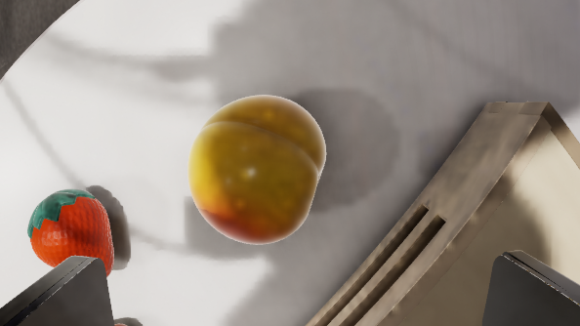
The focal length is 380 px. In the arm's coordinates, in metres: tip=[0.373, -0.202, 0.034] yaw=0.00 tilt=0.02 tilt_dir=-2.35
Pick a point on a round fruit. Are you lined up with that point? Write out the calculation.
Round fruit: pixel (260, 159)
Going straight down, the gripper lands at: (291, 219)
Error right in the picture ≈ -0.011 m
Error up in the picture ≈ 0.023 m
Picture right, in the arm's axes = (cos(yaw), sin(yaw)) = (cos(0.00), sin(0.00)) = (1.000, 0.000)
Picture up, in the arm's axes = (-sin(yaw), cos(yaw)) = (0.000, 1.000)
Move = error right × picture right + error up × picture up = -0.011 × (1.000, 0.000) + 0.023 × (0.000, 1.000) = (-0.011, 0.023) m
Goal = tip + move = (0.373, -0.202) + (-0.011, 0.023) = (0.362, -0.179) m
Length of the move = √((-0.011)² + 0.023²) = 0.025 m
Lined up (within 0.02 m)? 0.025 ≥ 0.02, so no
